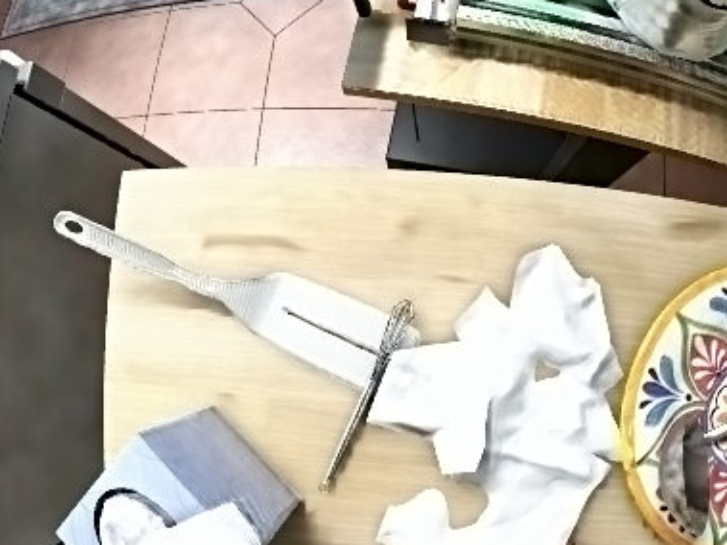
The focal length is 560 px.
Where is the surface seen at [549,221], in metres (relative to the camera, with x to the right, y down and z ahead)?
(0.151, -0.044, 0.437)

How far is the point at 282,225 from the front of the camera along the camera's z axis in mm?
464

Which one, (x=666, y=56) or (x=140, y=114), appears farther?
(x=140, y=114)

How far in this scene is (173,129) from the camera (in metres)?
1.502

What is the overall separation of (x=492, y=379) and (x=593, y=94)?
0.303m

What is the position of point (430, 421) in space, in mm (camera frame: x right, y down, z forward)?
(51, 114, 414)

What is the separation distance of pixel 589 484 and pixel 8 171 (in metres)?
0.702

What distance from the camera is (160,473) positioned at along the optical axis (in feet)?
1.043

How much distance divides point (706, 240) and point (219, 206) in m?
0.424

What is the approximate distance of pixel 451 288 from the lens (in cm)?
44.0

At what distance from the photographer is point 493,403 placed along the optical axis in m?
0.401

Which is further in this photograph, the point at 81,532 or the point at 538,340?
the point at 538,340

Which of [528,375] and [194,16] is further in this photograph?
[194,16]

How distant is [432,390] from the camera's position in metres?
0.428

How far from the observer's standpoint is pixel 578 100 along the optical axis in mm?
498

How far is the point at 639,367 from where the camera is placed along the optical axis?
0.398m

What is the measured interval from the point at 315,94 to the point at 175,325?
1122 mm
